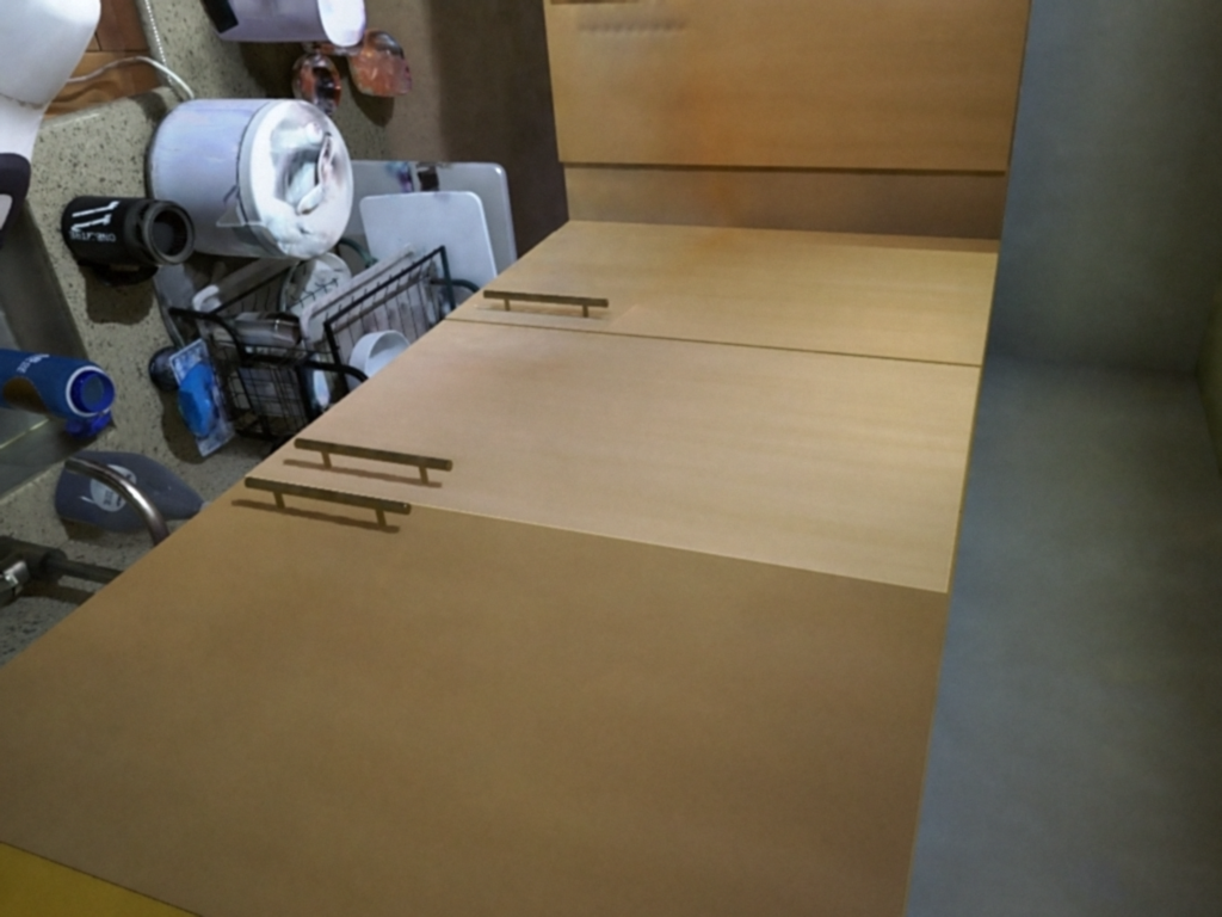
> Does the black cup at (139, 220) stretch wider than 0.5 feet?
yes
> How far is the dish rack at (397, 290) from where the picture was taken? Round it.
6 feet
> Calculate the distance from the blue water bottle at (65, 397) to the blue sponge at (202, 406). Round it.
1 foot
